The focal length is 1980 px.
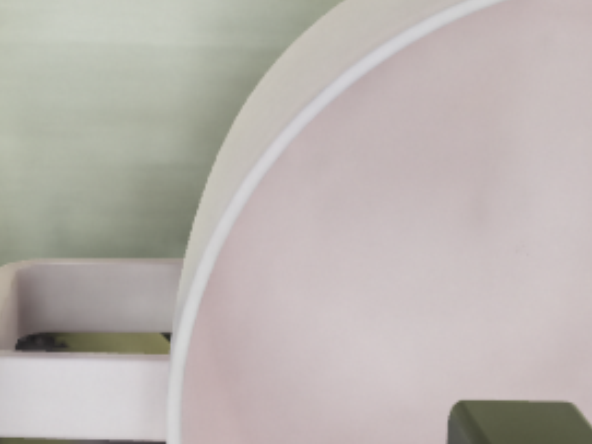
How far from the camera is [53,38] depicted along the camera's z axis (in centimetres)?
34.5

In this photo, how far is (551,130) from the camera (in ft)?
1.149

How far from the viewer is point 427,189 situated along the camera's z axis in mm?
351

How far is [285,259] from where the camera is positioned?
352 millimetres

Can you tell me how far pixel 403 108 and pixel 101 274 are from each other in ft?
0.206

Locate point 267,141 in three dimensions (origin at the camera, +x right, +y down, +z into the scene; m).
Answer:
(-0.004, -0.011, 0.265)

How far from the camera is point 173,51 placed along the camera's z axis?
0.346m

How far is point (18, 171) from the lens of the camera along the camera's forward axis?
35.0 cm

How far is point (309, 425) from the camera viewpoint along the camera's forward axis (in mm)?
355

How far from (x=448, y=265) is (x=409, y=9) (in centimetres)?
9.3

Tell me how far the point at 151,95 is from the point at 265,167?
3.54 inches

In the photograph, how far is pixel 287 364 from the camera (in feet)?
1.162

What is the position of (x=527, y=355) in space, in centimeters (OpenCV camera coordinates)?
(4.1, 2.4, 36.0)

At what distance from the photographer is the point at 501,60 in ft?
1.138

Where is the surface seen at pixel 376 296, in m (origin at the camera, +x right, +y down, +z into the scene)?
(0.014, 0.013, 0.355)
